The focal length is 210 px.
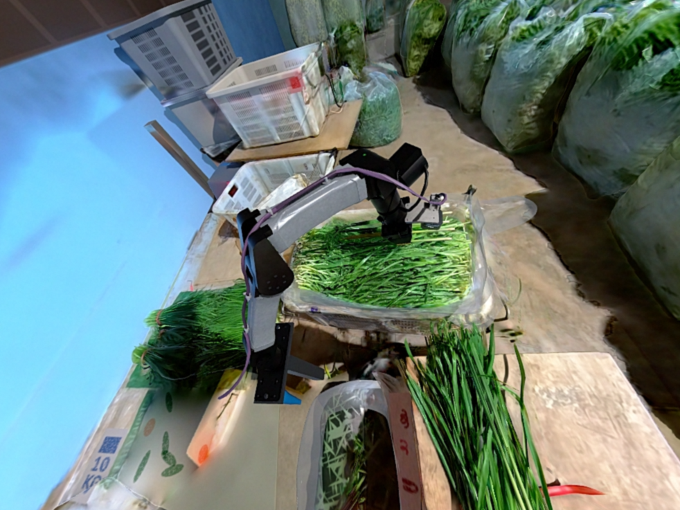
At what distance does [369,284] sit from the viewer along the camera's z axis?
2.165ft

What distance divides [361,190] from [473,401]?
50.5 cm

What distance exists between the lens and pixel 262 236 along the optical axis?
11.74 inches

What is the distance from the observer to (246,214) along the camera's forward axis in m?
0.336

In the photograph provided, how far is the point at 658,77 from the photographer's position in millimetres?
748

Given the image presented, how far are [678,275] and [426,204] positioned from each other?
952 millimetres

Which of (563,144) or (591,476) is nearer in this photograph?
(591,476)

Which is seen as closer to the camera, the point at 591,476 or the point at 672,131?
the point at 591,476

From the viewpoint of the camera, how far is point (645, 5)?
78.6 cm

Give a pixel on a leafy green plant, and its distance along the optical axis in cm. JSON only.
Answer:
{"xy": [493, 407], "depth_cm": 42.4}

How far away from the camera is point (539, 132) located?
1.226 m

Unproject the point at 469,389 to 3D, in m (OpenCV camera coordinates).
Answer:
(0.283, 0.295, 0.473)

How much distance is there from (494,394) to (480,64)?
2000 mm

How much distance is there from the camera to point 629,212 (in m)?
0.812

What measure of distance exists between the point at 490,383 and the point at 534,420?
0.341ft

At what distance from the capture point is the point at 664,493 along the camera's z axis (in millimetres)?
351

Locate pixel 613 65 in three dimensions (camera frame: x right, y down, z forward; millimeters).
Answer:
(1101, -769, 850)

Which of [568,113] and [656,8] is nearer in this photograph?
[656,8]
